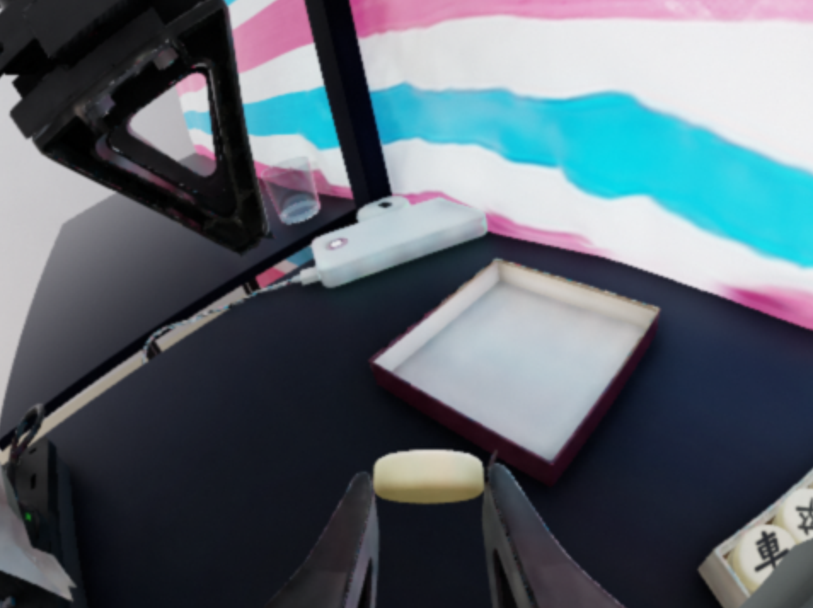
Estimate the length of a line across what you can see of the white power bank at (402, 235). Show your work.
Real size ≈ 14.9 cm
Opposite edges: (315, 265), (480, 210)
Size in the image = sqrt((480 - 315)^2 + (265 - 210)^2) = 174 px
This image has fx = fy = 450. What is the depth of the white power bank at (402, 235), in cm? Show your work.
Distance from the camera = focal length * real size / size in the image = 450 * 14.9 / 174 = 38.5 cm
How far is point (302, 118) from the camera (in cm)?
53.9
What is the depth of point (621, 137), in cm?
24.3
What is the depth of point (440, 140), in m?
0.386
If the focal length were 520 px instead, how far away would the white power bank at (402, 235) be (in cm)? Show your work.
Distance from the camera = focal length * real size / size in the image = 520 * 14.9 / 174 = 44.5 cm
